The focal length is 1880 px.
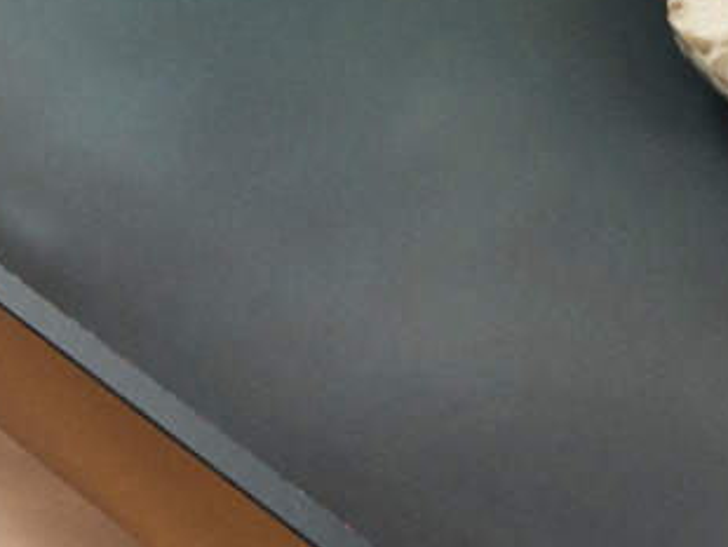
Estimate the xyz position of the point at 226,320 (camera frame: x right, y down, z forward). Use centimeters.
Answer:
(-1.3, 0.4, 17.9)

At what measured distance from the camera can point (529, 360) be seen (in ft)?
0.570

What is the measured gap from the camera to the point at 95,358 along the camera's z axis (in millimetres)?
123

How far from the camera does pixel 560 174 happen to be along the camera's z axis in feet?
0.618

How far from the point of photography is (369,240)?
0.605 feet

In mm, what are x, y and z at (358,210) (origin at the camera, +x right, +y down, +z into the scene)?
(-1, -6, 187)

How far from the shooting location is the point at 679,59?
19.8cm

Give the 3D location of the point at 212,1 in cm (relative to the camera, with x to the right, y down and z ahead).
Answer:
(-1.7, -3.0, 20.8)

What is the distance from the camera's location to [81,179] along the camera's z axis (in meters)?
0.192

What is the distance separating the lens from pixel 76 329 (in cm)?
12.5

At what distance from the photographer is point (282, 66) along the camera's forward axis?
201 millimetres

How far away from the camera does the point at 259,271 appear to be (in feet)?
0.600
